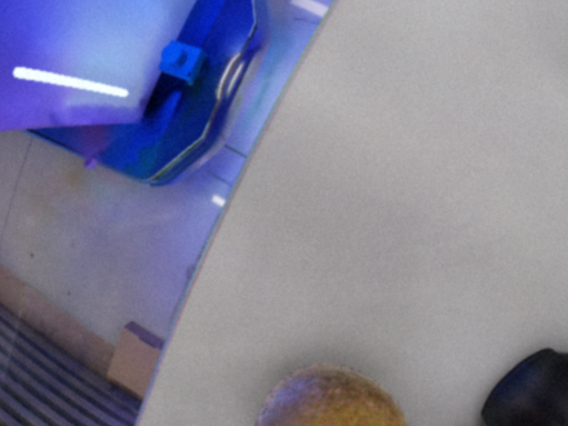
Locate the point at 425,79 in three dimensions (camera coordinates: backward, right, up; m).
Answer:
(-0.140, 0.052, 0.051)

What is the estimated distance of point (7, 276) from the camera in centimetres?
100.8

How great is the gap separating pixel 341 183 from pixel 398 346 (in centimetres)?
6.8

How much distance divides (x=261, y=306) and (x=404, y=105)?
0.310 feet

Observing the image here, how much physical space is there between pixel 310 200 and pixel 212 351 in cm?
7.4

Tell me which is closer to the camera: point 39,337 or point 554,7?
point 554,7

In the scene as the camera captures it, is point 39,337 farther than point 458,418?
Yes

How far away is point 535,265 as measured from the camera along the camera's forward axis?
139 mm

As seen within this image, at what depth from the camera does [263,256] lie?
152mm

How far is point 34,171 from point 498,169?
3.752ft

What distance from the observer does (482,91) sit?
0.137m

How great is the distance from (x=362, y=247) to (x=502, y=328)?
6.9 centimetres

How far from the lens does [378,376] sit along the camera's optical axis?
0.150m

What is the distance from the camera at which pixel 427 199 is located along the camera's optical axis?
143mm

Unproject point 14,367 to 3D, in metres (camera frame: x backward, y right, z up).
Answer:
(-0.826, -0.710, -0.374)

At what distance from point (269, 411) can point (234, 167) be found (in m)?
0.814

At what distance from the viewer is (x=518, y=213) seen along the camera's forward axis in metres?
0.139

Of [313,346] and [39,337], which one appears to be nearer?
[313,346]

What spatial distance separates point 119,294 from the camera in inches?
37.88

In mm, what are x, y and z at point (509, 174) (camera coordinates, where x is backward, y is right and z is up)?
(-138, 87, 16)

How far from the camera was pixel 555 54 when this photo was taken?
0.430 feet
